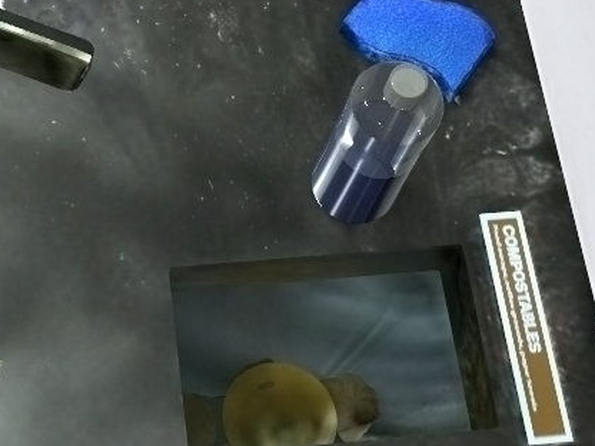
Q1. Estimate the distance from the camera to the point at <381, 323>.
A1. 1.305m

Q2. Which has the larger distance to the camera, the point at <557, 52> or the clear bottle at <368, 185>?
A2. The clear bottle at <368, 185>

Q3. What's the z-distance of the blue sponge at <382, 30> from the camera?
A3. 0.976m

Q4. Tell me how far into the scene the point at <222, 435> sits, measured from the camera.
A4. 1.329m

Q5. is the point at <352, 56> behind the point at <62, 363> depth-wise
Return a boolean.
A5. True

